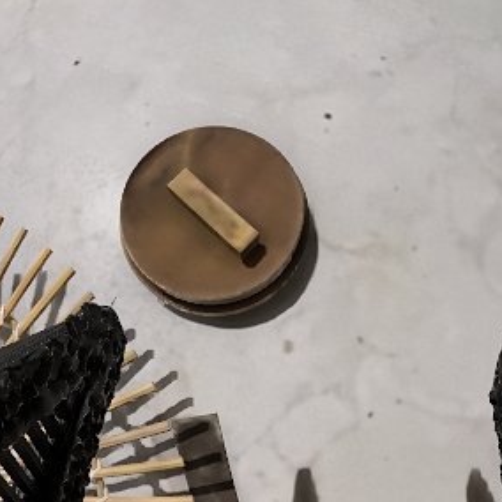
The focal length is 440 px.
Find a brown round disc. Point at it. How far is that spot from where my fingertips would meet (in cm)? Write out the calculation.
Where the fingertips would meet: pixel (307, 348), depth ~ 9.6 cm
Brown round disc: pixel (198, 204), depth ~ 23.1 cm
Forward = object depth - fingertip depth = 23.1 - 9.6 = 13.5 cm
Right of the fingertips ~ -5.8 cm
Down from the fingertips ~ -2.9 cm
Total distance = sqrt(forward**2 + right**2 + down**2) = sqrt(13.5**2 + (-5.8)**2 + (-2.9)**2) = 15.0 cm
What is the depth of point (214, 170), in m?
0.255
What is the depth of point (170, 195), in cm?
24.6
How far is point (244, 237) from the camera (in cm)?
22.6
